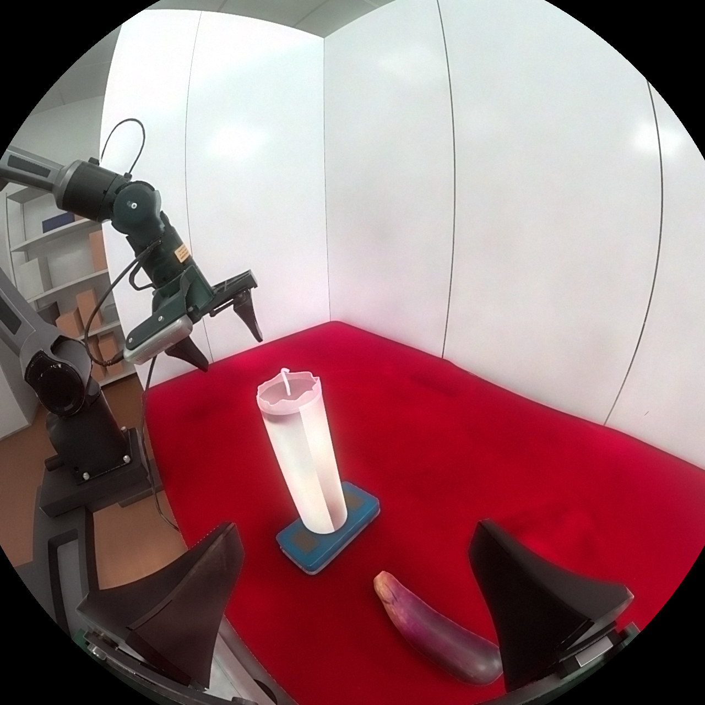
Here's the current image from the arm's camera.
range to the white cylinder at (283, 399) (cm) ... 19.5
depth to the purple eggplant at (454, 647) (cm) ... 11.4
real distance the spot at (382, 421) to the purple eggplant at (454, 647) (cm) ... 34.4
